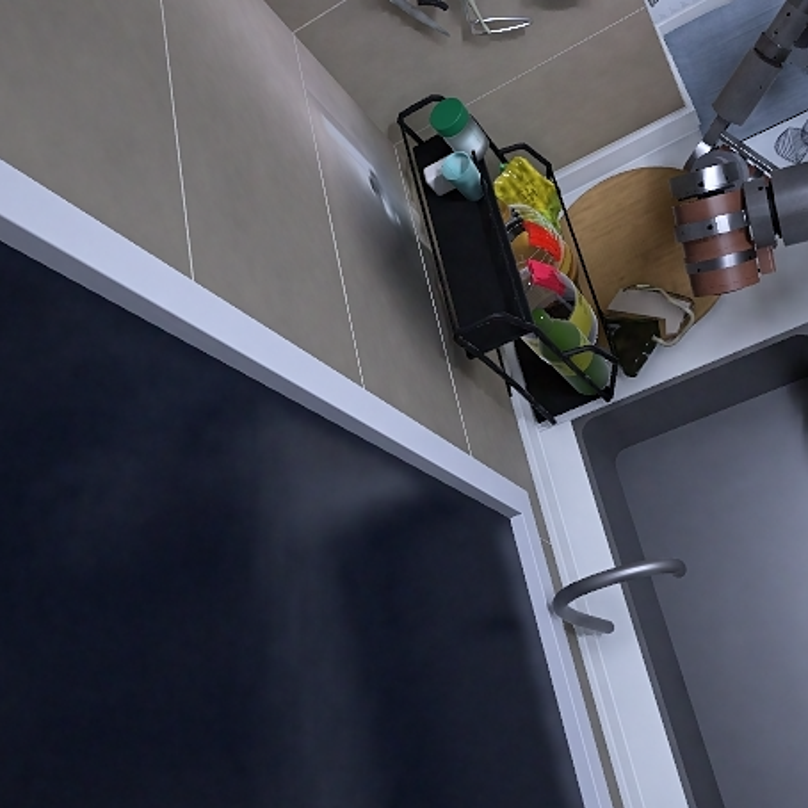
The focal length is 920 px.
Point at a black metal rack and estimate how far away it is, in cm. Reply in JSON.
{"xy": [479, 242], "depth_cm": 146.7}
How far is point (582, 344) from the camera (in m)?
1.512
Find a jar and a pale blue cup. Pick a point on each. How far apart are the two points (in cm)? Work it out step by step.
Jar: pixel (444, 114), depth: about 144.2 cm
Pale blue cup: pixel (460, 177), depth: about 142.8 cm
Offset across the image: about 10.4 cm
Depth offset = 144.2 - 142.8 = 1.4 cm
Straight-line distance = sqrt(offset across the image^2 + depth offset^2) = sqrt(10.4^2 + 1.4^2) = 10.5 cm
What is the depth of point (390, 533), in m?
1.013
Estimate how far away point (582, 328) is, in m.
1.612
